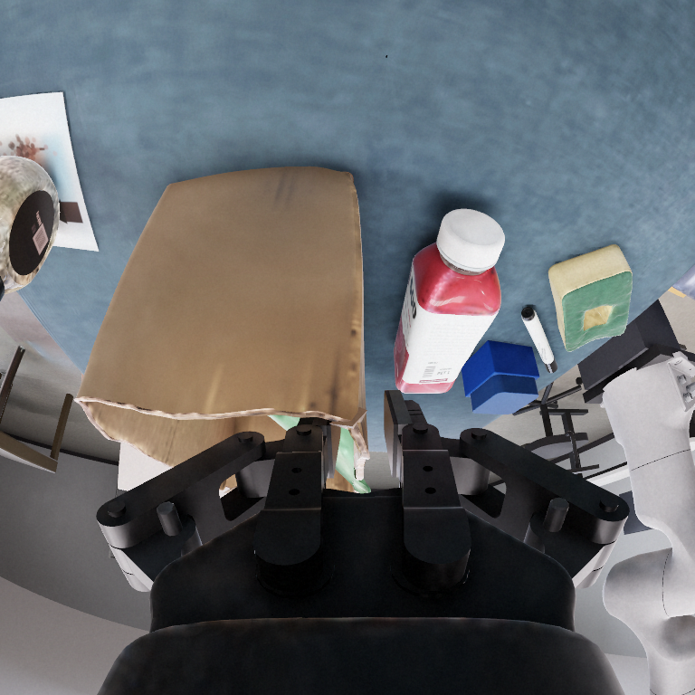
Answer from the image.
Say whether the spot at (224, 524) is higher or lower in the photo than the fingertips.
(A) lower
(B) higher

(A) lower

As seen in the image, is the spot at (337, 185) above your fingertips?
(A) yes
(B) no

(A) yes

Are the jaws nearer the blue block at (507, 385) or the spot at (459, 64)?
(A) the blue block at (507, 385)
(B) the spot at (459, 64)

(B) the spot at (459, 64)

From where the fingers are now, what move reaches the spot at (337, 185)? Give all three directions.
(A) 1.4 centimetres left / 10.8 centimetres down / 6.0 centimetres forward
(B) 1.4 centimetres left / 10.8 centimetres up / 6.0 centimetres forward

(B) 1.4 centimetres left / 10.8 centimetres up / 6.0 centimetres forward

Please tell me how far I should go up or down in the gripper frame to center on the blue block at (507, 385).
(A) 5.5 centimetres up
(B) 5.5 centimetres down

(B) 5.5 centimetres down

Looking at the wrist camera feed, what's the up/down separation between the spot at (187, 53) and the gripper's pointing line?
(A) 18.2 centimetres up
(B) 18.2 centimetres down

(A) 18.2 centimetres up

